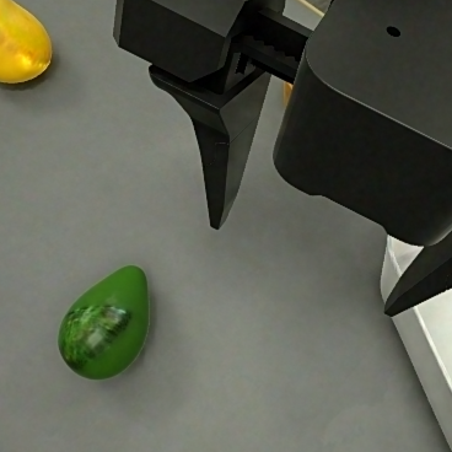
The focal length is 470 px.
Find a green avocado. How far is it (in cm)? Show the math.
Position in the image: (109, 306)
Endpoints: (68, 367), (148, 287)
Size in pixels = sqrt((148 - 68)**2 + (367 - 287)**2) = 113 px
Actual size ~ 7.8 cm
Depth = focal length * actual size / size in pixels = 470 * 7.8 / 113 = 32.4 cm
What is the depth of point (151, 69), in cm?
15.6
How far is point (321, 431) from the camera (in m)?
0.349
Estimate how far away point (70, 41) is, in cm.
51.9
